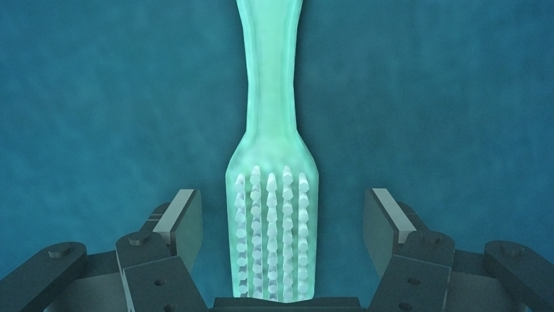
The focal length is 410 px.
Operator: Estimate the true distance between the surface at x=514, y=71 and the surface at x=422, y=27. Tell me briefly.
Robot: Around 4.0 centimetres, point to point.
Operator: Which one is farther, camera-wise: the surface at x=94, y=304 or the surface at x=387, y=163? Tell me briefly.
Robot: The surface at x=387, y=163 is the farther one.
Operator: Compute the depth of the surface at x=546, y=202 in camera coordinates. Tell me briefly.
Robot: Around 17.1 centimetres.
Operator: Between the surface at x=166, y=227 and the surface at x=422, y=27, which is nearer the lens? Tell me briefly.
Robot: The surface at x=166, y=227 is in front.
Operator: distance the surface at x=166, y=227 and the surface at x=94, y=304
Tell me briefly.
Robot: It comes to 2.7 centimetres.
Operator: In this photo, does the surface at x=514, y=71 lie less than 8.8 centimetres from the point the shot was taken from? Yes or no?
Robot: no
